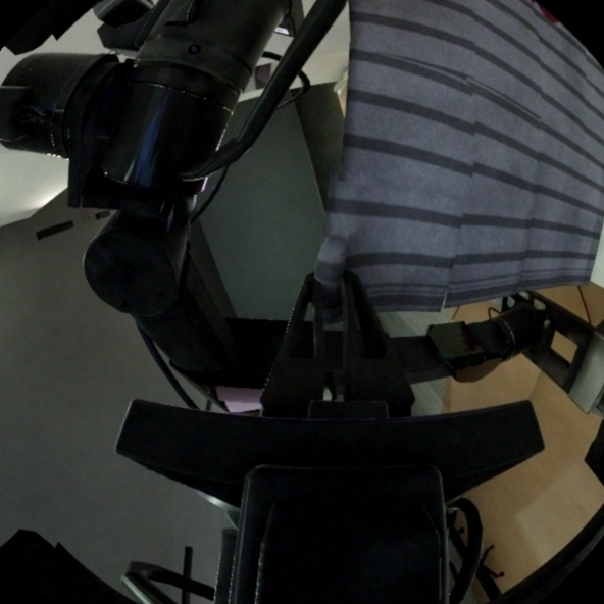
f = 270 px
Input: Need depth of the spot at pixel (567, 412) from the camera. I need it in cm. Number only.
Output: 78.4
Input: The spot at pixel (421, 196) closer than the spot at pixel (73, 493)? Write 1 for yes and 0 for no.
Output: 1
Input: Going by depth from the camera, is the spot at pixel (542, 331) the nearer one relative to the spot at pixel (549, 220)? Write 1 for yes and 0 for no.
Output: 0
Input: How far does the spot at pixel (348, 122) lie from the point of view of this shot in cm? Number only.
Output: 11.0
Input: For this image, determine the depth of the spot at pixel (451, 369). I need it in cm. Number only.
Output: 30.2
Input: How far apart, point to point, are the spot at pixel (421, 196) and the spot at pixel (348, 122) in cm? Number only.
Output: 5.5
